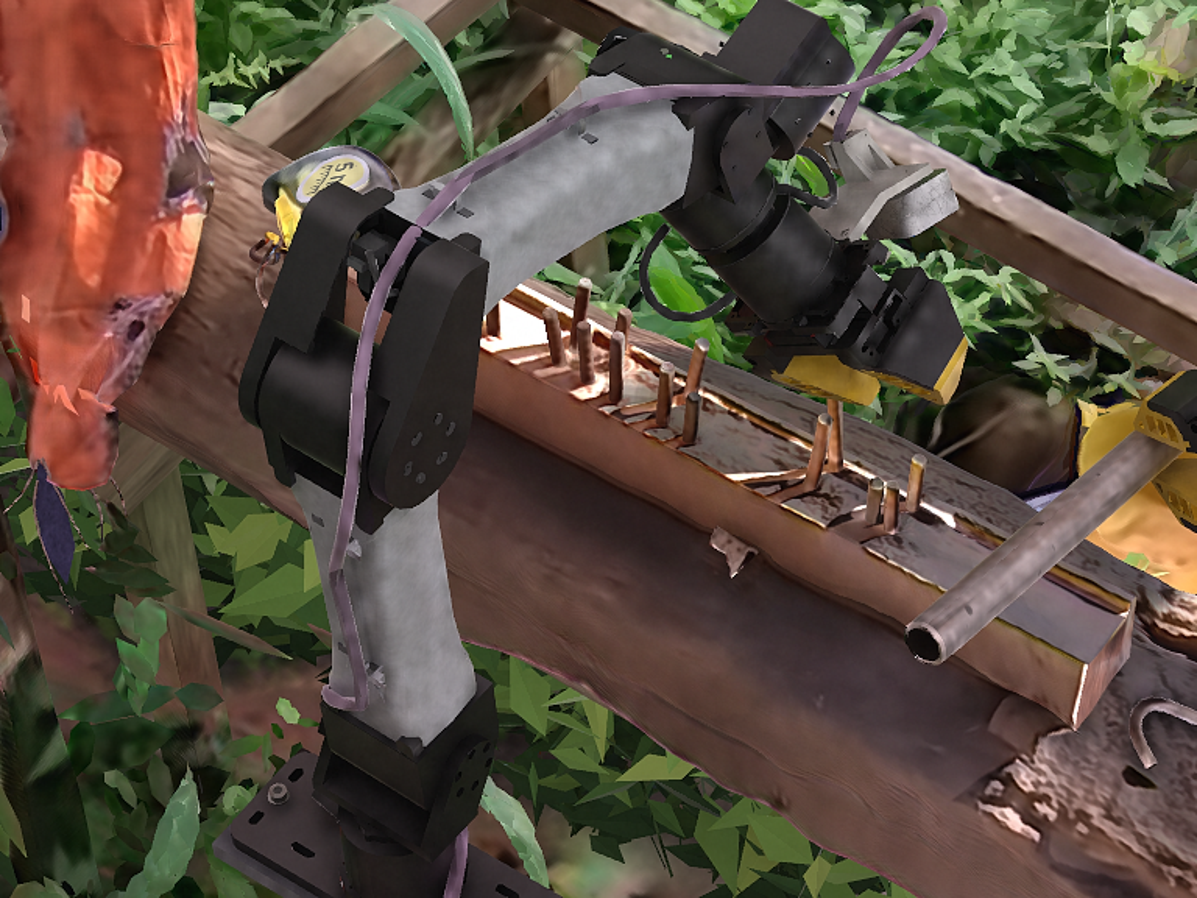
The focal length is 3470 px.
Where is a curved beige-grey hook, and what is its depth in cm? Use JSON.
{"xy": [1146, 753], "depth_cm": 194.0}
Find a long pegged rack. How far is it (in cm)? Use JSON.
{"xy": [527, 370], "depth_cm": 208.7}
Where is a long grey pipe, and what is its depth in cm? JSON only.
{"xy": [967, 621], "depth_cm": 182.2}
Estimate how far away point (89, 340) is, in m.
2.22
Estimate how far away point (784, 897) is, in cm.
281.6
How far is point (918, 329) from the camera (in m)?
1.82
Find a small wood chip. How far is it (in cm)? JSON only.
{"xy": [737, 546], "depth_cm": 203.8}
